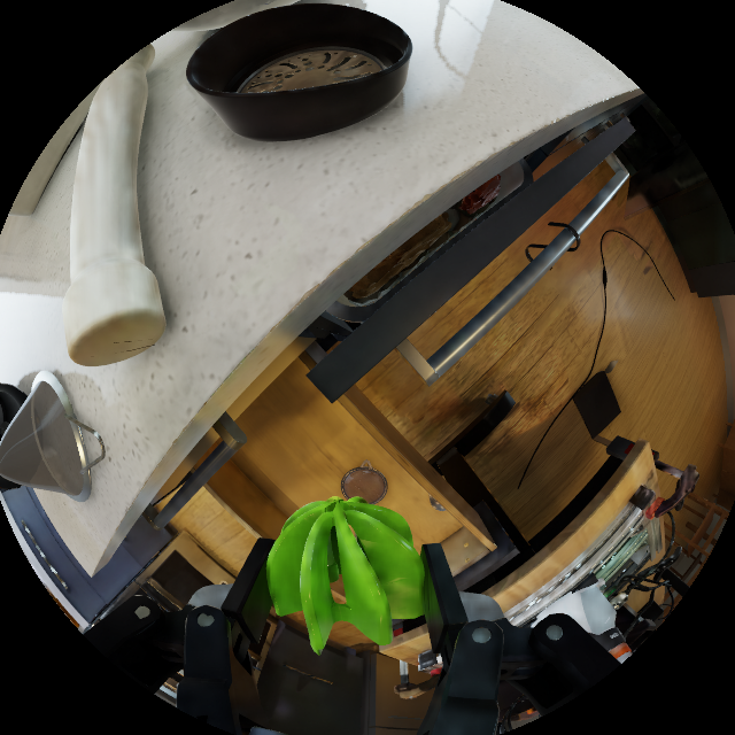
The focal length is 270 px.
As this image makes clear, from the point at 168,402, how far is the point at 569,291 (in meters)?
1.364

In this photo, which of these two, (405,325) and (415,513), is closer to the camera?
(405,325)

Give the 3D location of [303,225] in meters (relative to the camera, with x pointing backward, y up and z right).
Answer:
(-0.081, 0.048, -0.022)

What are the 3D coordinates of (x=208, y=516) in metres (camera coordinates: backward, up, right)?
(-1.092, -0.782, -0.836)

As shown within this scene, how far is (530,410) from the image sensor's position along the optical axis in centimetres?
100.0

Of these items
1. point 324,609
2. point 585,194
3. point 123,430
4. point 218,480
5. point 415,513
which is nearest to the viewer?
point 324,609

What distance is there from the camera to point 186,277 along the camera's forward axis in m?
0.083

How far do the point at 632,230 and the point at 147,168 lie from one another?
79.23 inches

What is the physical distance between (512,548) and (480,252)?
1.365ft

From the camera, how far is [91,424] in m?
0.091

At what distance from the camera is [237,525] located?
3.572 ft

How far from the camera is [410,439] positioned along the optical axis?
1022 mm

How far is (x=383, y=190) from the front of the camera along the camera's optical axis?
79mm

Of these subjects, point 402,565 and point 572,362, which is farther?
point 572,362

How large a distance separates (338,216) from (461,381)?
0.995 meters

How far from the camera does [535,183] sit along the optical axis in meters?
0.112

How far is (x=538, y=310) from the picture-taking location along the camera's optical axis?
37.89 inches
